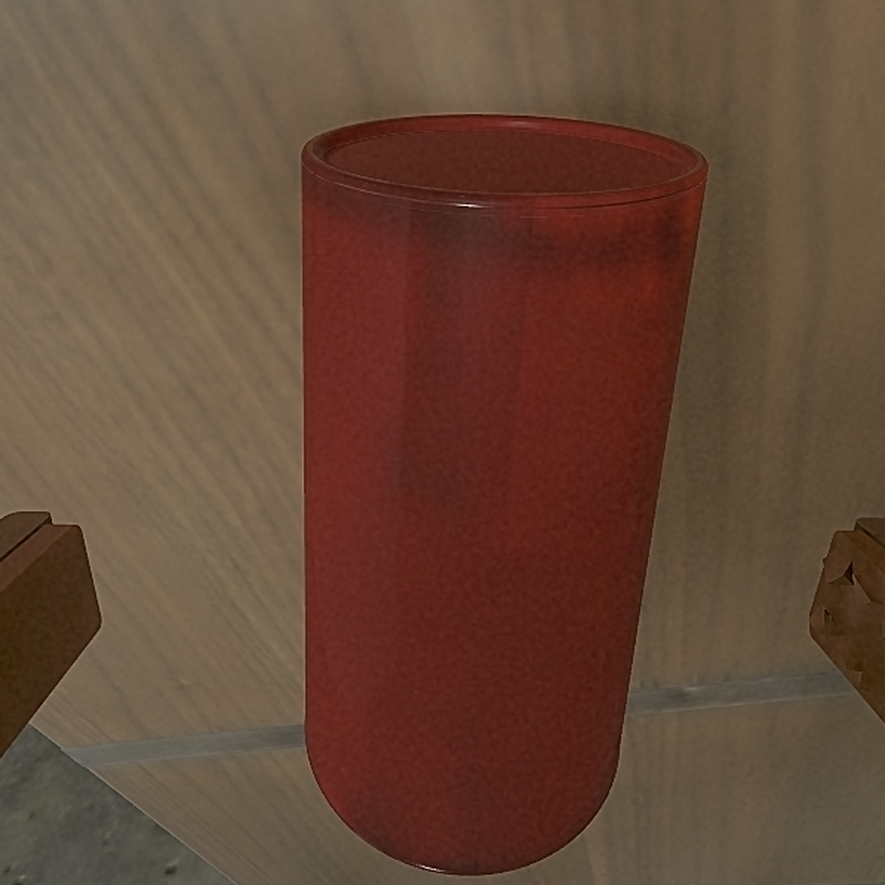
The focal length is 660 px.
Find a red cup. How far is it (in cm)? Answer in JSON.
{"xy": [537, 415], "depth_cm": 8.5}
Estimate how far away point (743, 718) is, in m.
0.25
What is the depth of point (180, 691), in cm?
25.1
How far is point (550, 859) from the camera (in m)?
0.36
